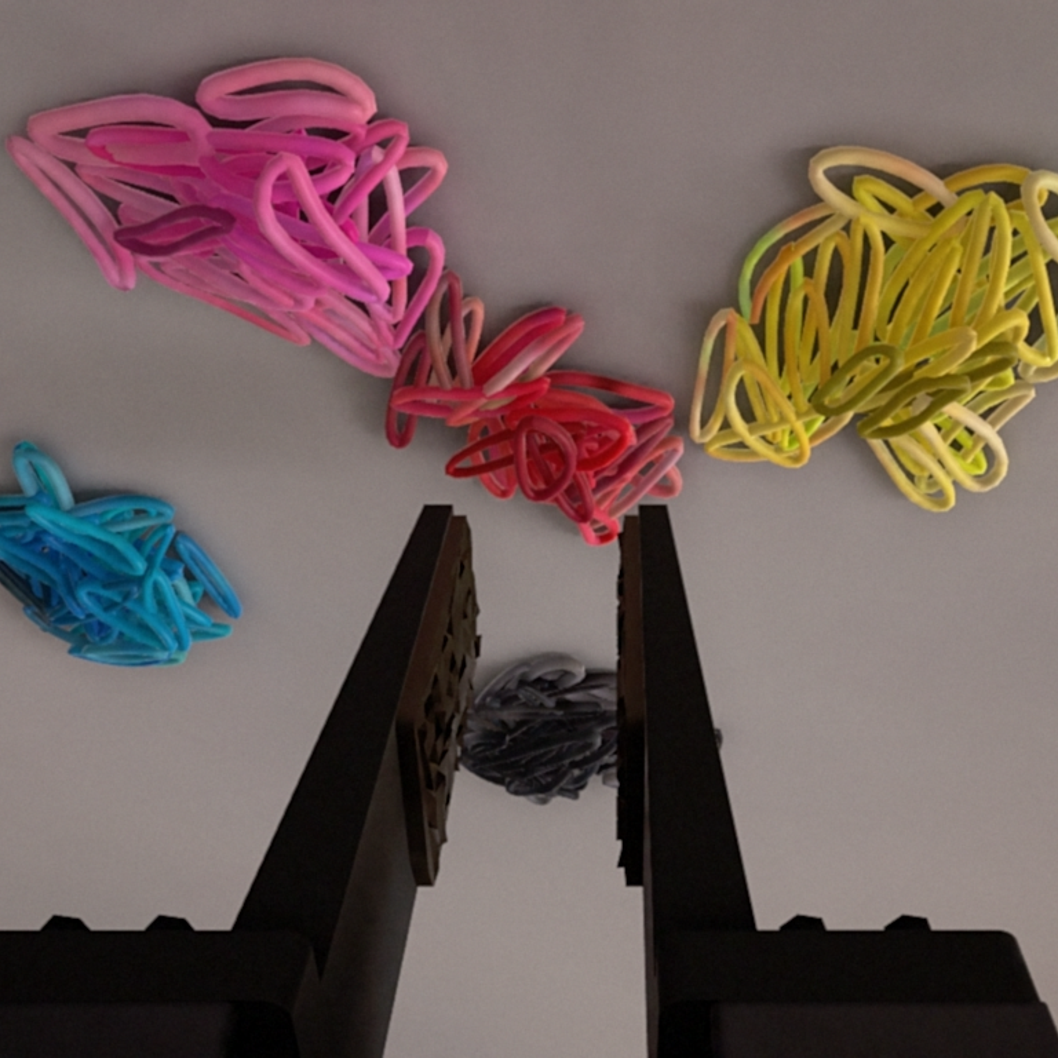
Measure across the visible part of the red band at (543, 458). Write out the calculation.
Actual size ≈ 1.1 cm
Opposite edges: (514, 458), (577, 458)
Size in pixels = 577 - 514 = 63 px
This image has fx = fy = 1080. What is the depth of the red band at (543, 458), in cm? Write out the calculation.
Depth = focal length * actual size / size in pixels = 1080 * 1.1 / 63 = 18.9 cm
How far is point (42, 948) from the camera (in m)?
0.08
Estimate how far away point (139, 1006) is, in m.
0.07
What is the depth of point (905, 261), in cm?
15.2
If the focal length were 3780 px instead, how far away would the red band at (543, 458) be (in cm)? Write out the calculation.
Depth = focal length * actual size / size in pixels = 3780 * 1.1 / 63 = 66.0 cm
